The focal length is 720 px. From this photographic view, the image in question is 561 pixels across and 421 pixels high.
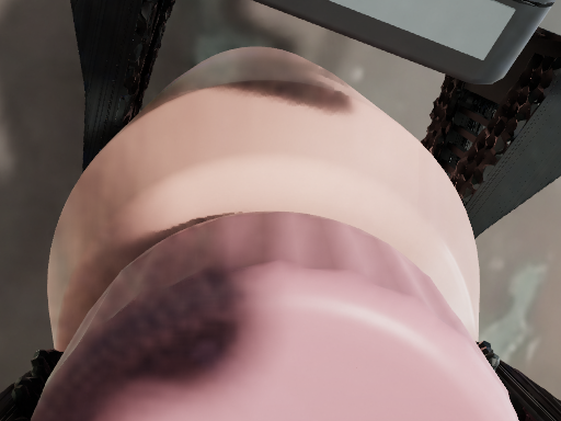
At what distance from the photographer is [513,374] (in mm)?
86

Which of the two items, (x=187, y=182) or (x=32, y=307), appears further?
(x=32, y=307)

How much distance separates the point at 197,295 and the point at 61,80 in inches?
9.30

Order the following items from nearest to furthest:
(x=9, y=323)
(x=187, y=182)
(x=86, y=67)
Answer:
(x=187, y=182), (x=86, y=67), (x=9, y=323)

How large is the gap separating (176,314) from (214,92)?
58mm

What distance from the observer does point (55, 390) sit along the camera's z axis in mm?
70

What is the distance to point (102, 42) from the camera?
14.4 centimetres

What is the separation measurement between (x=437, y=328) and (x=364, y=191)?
3.3 cm

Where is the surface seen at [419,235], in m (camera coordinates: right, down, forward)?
(0.019, 0.003, 0.101)

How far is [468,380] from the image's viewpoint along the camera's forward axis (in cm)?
7.0

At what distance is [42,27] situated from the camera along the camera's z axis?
10.95 inches

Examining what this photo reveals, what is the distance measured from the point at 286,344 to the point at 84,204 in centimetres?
5.6

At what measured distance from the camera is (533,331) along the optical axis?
40.1 cm

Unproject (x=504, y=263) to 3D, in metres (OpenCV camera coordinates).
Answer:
(0.119, 0.028, 0.389)

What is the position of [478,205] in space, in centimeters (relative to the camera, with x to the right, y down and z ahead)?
(4.3, -0.1, 16.0)

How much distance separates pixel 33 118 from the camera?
0.915ft

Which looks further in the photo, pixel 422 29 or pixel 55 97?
pixel 55 97

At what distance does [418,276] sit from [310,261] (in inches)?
0.75

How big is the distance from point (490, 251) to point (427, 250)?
29.8 cm

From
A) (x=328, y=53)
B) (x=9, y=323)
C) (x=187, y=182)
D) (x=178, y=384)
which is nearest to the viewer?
(x=178, y=384)

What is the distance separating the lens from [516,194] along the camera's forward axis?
15.8 cm

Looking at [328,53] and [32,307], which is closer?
[32,307]

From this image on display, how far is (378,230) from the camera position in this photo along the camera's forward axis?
0.097m
